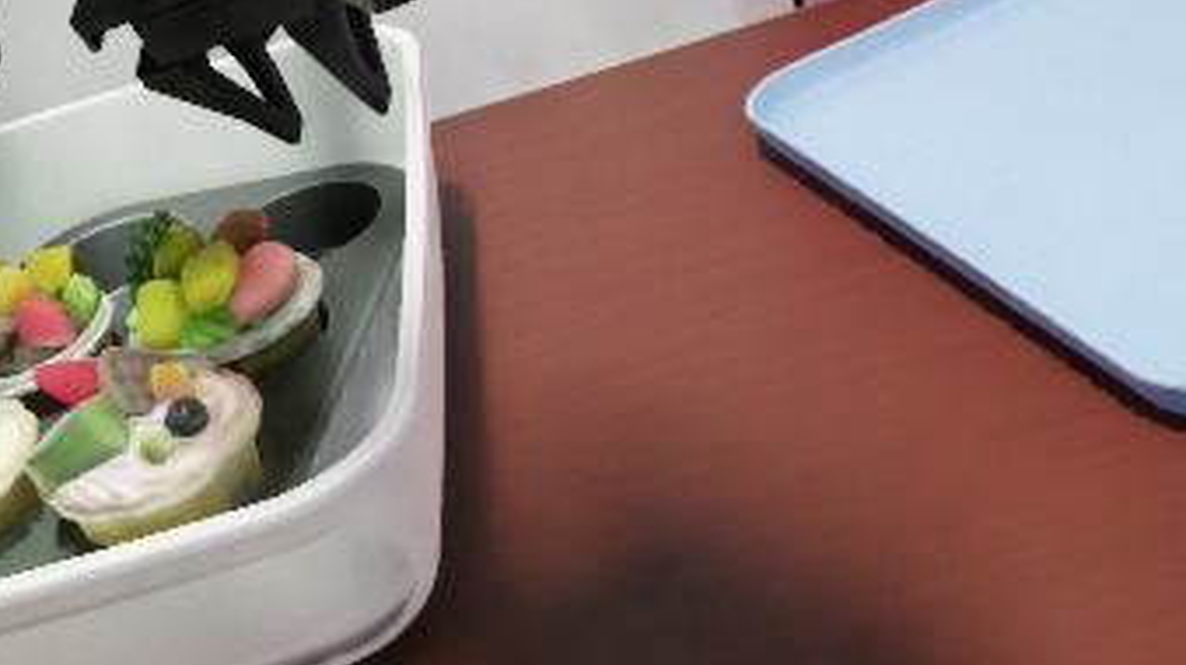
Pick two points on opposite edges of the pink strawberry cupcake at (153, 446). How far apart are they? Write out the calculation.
Real size: about 6.9 cm
Opposite edges: (35, 446), (254, 446)
Size in pixels = 254 - 35 = 219 px
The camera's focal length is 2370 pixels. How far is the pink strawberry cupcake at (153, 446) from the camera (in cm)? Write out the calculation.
Depth = focal length * real size / size in pixels = 2370 * 6.9 / 219 = 74.7 cm
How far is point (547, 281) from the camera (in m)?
0.887
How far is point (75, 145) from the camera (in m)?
0.992
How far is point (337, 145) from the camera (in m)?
0.985
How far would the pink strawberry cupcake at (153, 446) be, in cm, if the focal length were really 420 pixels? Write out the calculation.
Depth = focal length * real size / size in pixels = 420 * 6.9 / 219 = 13.2 cm
